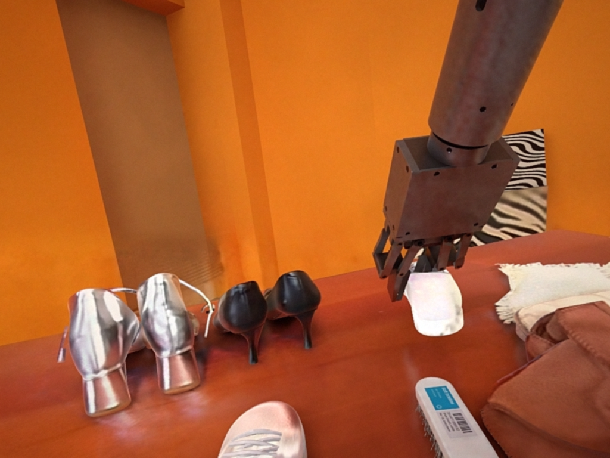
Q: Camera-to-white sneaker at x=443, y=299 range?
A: Around 36.7 centimeters.
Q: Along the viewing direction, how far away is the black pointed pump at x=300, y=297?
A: Around 45.4 centimeters.
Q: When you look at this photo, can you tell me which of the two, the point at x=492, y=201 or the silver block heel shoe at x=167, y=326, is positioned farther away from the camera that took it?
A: The silver block heel shoe at x=167, y=326.
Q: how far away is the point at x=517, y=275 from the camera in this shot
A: Around 58.9 centimeters.
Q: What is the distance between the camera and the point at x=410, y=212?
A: Around 28.1 centimeters.
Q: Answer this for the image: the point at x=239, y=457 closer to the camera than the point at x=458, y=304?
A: Yes.
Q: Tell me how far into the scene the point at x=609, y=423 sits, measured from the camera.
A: Around 27.4 centimeters.
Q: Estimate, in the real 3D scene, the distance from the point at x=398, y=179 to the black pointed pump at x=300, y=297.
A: Around 23.2 centimeters.
